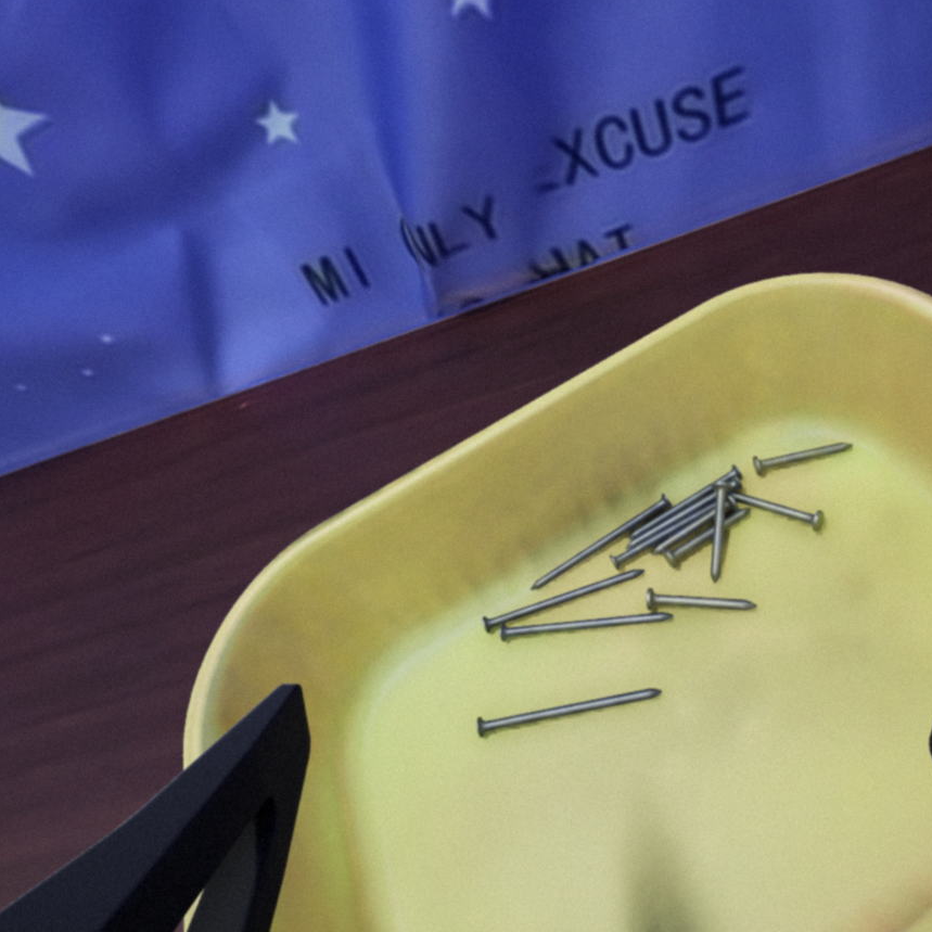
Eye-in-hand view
**Question:** Which way is the point at (864, 665) from the fingertips, left or right, and how far?
**Answer:** About 8 centimeters to the right, I think.

**Question:** my fingertips and the long silver nail @ (650, 694), less than 5 centimeters apart? Answer yes or no.
**Answer:** no

**Question:** Under 6 centimeters from my fingertips to the point at (916, 553)? Answer yes or no.
**Answer:** no

**Question:** In this picture, the point at (497, 573) is left of the gripper or right?
**Answer:** The answer is left.

